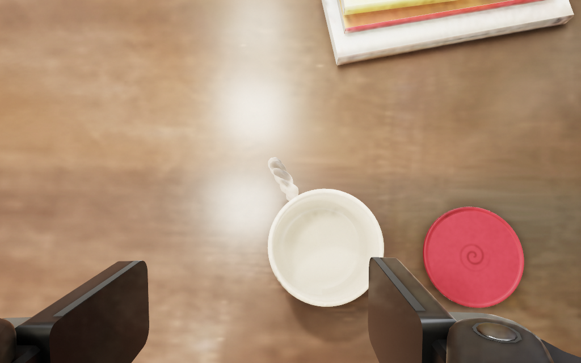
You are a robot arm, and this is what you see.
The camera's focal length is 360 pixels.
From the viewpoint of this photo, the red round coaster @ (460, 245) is 0.324 metres away.
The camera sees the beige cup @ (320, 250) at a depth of 0.324 metres.
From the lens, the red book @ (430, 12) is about 0.344 metres away.
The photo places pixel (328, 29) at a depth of 0.367 metres.
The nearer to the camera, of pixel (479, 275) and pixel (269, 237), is pixel (269, 237).
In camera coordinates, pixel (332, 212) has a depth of 0.328 metres.
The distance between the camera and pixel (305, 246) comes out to 0.325 metres.
